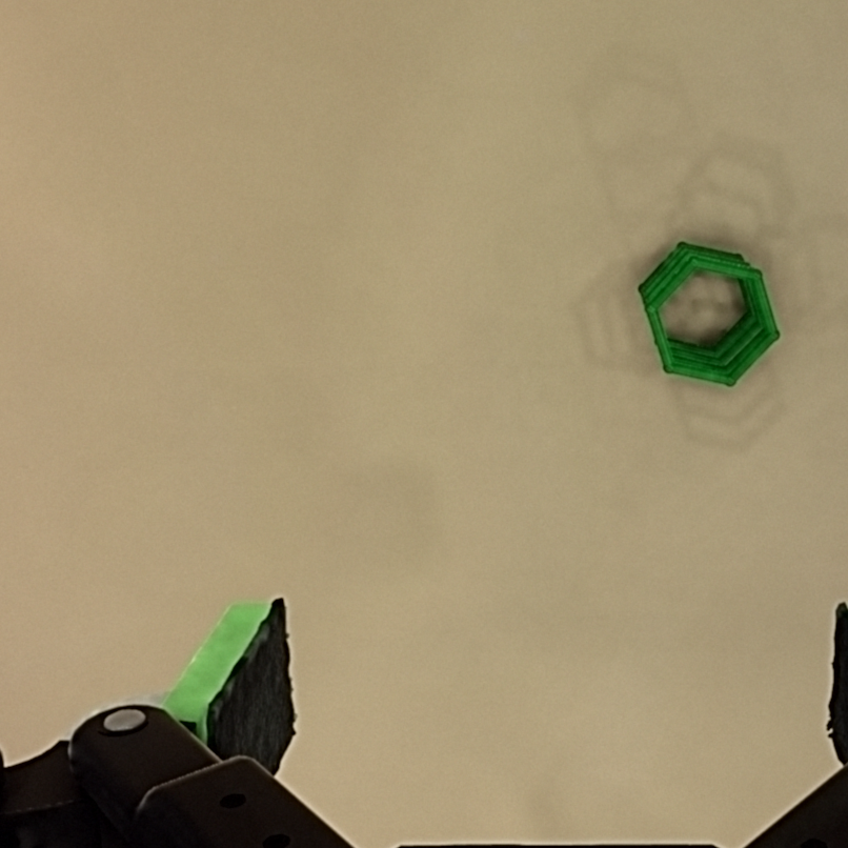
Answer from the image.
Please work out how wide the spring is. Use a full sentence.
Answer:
Measured across, the spring comes to 3.2cm.
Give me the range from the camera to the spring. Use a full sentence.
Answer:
The camera depth at the spring is 32.2cm.
